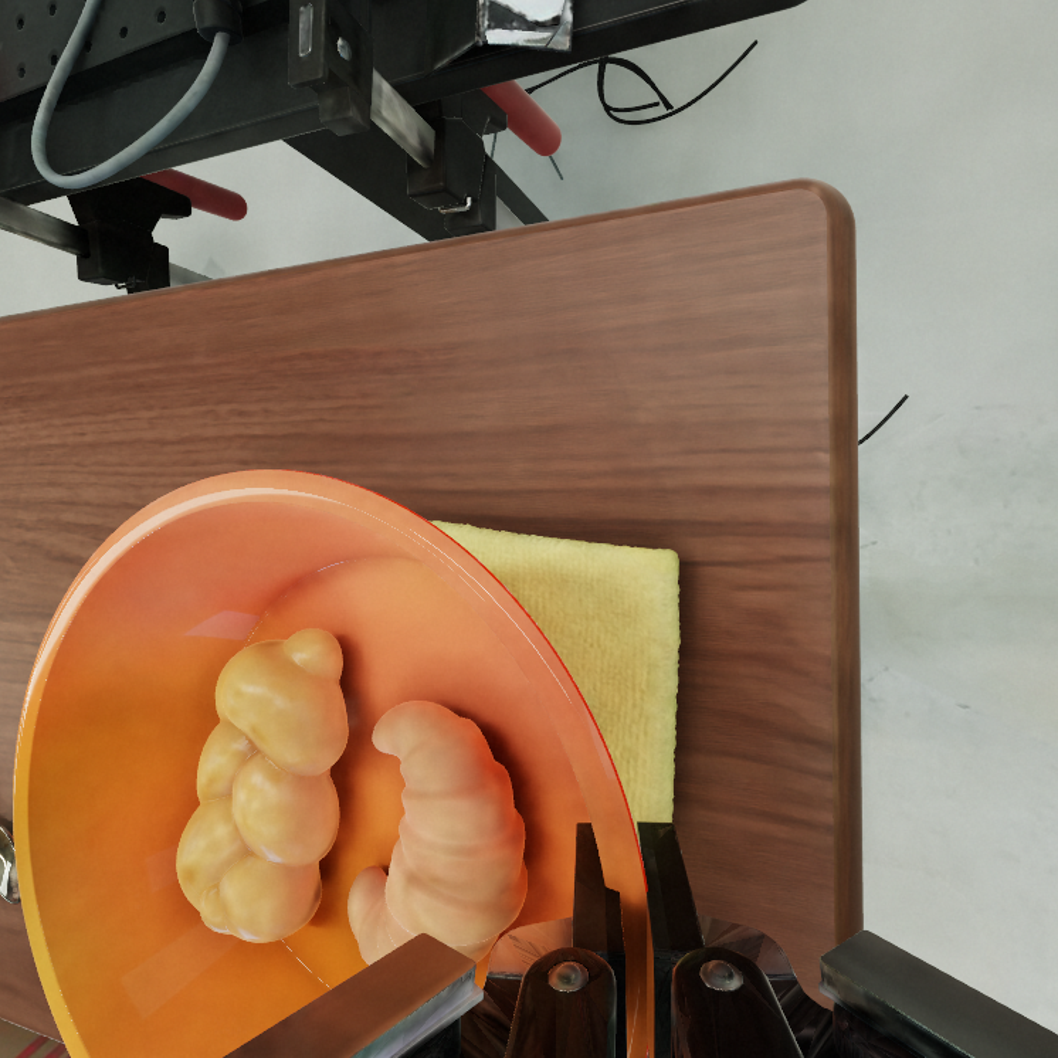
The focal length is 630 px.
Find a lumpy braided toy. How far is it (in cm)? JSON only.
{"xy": [241, 871], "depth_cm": 15.0}
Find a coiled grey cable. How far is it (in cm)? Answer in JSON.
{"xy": [48, 98], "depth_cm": 30.3}
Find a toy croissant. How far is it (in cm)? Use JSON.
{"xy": [447, 853], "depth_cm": 13.0}
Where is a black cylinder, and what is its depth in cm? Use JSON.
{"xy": [219, 13], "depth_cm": 26.2}
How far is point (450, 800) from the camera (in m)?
0.13
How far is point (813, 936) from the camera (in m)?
0.18
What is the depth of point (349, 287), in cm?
23.3
